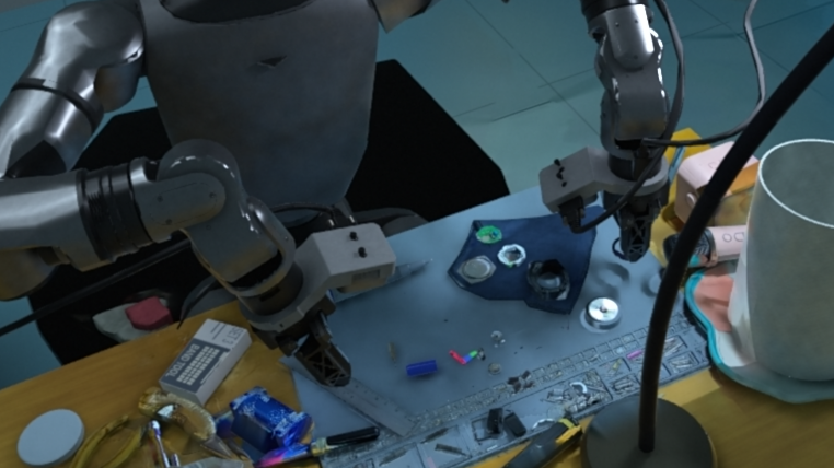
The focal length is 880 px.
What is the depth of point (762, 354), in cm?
78.3
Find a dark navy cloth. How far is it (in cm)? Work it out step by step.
Position in the image: (553, 240)
Opposite edges: (464, 242), (587, 272)
Size in the image = sqrt((587 - 464)^2 + (272 - 242)^2) = 127 px
Actual size ≈ 13.6 cm
Distance = focal length * actual size / size in the image = 880 * 13.6 / 127 = 94.2 cm
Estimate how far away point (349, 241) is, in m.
0.692
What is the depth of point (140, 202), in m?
0.581
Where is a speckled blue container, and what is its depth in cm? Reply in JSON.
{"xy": [270, 421], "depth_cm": 76.6}
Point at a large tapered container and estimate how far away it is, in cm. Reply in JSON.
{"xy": [779, 315], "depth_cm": 74.9}
